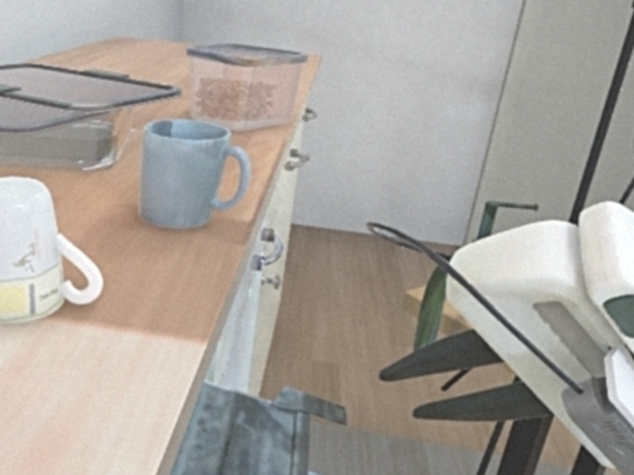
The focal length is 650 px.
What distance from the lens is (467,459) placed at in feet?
5.987

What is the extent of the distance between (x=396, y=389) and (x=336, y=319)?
1.359 feet

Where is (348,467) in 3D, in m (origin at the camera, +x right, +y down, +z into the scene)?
(0.065, 0.584, 1.702)

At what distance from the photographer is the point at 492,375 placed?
223.3 cm

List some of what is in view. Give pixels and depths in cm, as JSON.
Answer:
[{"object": "mug", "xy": [173, 153], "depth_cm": 57.8}]

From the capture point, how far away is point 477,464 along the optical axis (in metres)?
1.812

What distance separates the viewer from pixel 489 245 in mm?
412

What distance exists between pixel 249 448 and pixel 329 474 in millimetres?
1295

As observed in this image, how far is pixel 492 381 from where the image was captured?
2.203 metres

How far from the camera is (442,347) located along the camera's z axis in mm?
469

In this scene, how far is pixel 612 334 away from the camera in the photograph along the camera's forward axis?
38.7cm

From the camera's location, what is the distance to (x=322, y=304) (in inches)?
98.14

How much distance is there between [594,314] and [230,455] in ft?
0.776

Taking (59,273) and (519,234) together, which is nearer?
(519,234)

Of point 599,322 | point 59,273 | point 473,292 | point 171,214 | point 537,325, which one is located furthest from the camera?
point 171,214

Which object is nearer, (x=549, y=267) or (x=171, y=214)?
(x=549, y=267)

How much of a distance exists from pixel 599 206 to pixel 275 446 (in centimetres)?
25.8

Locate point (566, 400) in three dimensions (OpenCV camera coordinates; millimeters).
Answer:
(128, 87, 381)
